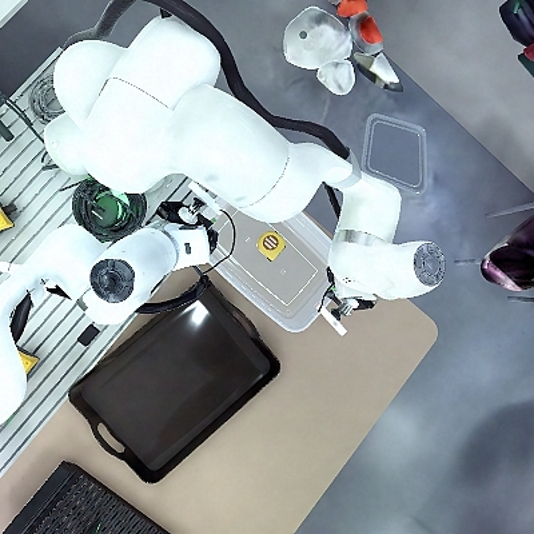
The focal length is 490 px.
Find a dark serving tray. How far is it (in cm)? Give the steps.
Pixel: (190, 354)
Edges: (134, 333), (215, 431)
Apparent span = √((215 − 134)² + (431 − 333)²) = 127 px
Real span ≈ 28.4 cm
Distance from the camera = focal length × real span / apparent span = 490 × 28.4 / 127 = 109.6 cm
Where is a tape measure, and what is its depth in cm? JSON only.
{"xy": [267, 242], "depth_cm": 111.8}
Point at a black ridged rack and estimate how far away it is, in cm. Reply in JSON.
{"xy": [51, 497], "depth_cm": 102.1}
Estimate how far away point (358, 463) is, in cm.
209.9
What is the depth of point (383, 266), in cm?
76.4
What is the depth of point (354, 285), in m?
0.81
